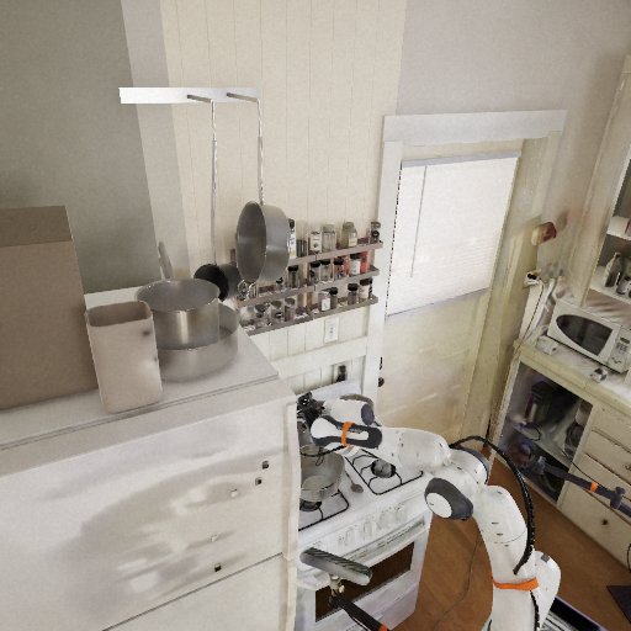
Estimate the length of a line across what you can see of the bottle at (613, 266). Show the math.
Physical span ≈ 19.3 cm
Edge pixels: (606, 286), (618, 252)
Span in pixels = √((618 - 606)² + (286 - 252)²) = 36 px
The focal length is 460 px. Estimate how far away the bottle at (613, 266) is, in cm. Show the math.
Depth = focal length × physical span / span in pixels = 460 × 19.3 / 36 = 246.6 cm
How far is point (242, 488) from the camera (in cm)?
105.1
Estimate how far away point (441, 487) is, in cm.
114.6
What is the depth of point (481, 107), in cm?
191.1
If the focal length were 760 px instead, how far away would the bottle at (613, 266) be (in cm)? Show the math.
Depth = focal length × physical span / span in pixels = 760 × 19.3 / 36 = 407.4 cm
